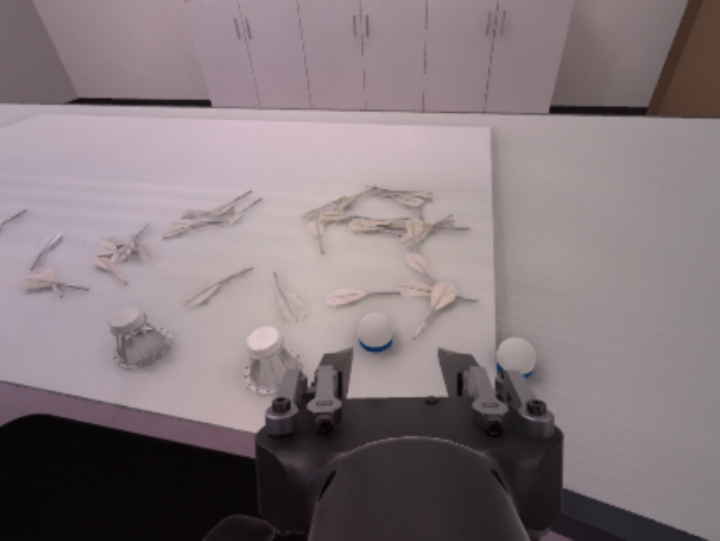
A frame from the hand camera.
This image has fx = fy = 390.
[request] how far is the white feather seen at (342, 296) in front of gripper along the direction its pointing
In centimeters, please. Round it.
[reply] ~11 cm
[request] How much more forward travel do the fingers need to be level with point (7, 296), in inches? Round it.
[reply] ~5 in
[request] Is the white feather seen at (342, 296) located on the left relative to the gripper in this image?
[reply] yes
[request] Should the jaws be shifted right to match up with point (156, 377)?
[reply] no
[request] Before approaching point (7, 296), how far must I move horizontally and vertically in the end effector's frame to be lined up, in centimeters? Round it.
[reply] left 36 cm, up 1 cm
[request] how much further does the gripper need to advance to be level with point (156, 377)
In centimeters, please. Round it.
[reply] ~4 cm
